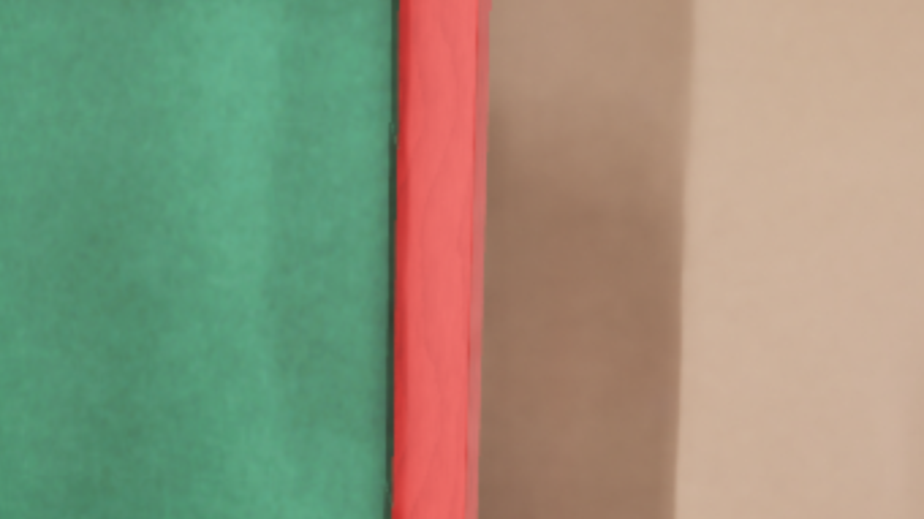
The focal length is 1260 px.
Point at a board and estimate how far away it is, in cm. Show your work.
Pixel: (452, 31)
Endpoints: (394, 352), (480, 353)
Size in pixels = √((480 − 394)² + (353 − 352)²) = 86 px
Real size ≈ 1.9 cm
Depth = focal length × real size / size in pixels = 1260 × 1.9 / 86 = 27.8 cm
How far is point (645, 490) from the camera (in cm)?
32.8
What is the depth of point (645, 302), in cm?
32.7
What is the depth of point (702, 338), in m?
0.326
